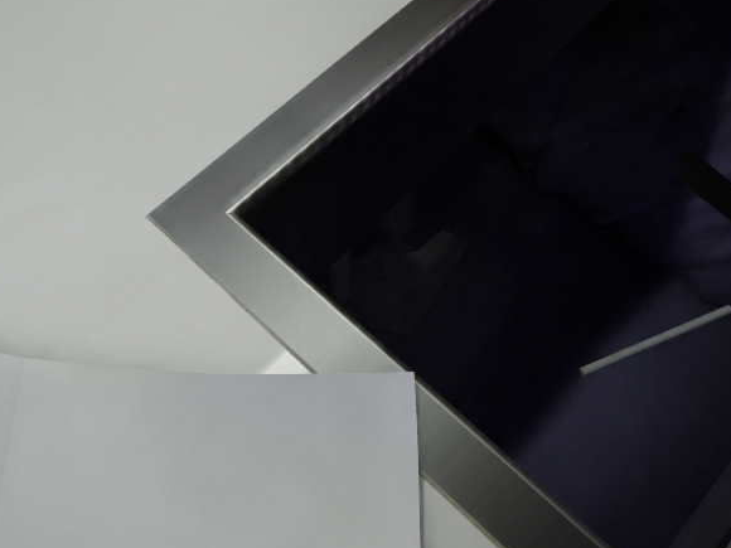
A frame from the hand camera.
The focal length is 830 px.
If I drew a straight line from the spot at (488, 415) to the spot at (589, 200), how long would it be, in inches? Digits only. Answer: 7.6
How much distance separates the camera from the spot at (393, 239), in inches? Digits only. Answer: 25.8
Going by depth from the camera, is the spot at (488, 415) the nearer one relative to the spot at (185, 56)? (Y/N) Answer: N.
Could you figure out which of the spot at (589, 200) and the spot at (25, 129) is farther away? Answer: spot at (589, 200)
